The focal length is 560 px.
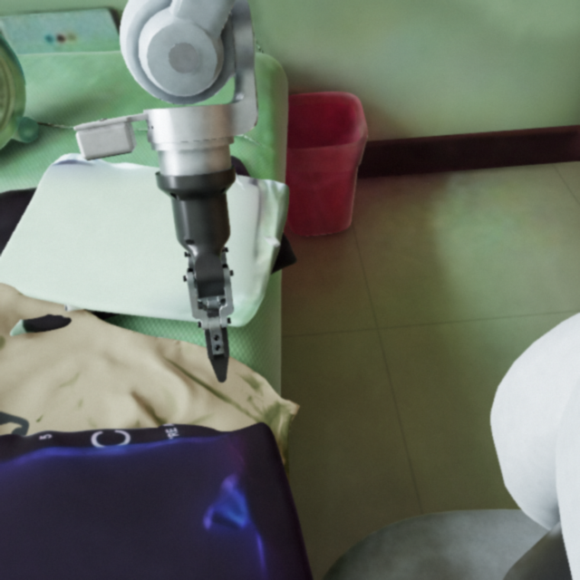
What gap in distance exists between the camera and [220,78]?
0.45 meters

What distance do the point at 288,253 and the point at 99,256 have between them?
0.24 metres

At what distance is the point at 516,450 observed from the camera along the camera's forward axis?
0.21 m

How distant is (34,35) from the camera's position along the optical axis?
1206mm

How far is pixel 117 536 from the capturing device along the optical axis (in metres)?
0.47

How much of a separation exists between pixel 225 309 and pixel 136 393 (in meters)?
0.19

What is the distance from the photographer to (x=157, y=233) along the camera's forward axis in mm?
731

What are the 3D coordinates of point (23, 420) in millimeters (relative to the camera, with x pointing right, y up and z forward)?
(-281, -138, 591)

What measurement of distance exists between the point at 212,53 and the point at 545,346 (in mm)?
332

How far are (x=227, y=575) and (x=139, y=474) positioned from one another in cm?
13.0

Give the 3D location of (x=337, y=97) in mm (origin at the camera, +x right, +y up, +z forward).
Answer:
(115, 464, 1355)

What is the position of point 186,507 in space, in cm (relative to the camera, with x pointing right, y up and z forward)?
(-9.1, -19.1, 49.4)

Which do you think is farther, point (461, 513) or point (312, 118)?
point (312, 118)

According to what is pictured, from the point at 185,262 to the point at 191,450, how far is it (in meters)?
0.24

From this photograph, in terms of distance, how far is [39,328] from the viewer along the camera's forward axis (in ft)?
2.11

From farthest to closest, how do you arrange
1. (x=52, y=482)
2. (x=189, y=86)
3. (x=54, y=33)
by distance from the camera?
(x=54, y=33) > (x=52, y=482) > (x=189, y=86)

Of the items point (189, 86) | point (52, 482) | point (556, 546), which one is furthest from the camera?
point (52, 482)

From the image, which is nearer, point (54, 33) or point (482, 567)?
point (482, 567)

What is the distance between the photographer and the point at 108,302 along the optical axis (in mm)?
646

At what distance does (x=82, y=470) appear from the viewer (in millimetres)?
507

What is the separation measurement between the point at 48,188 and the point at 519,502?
28.68 inches

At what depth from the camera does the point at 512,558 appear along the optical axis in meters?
0.65

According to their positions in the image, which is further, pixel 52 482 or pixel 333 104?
pixel 333 104
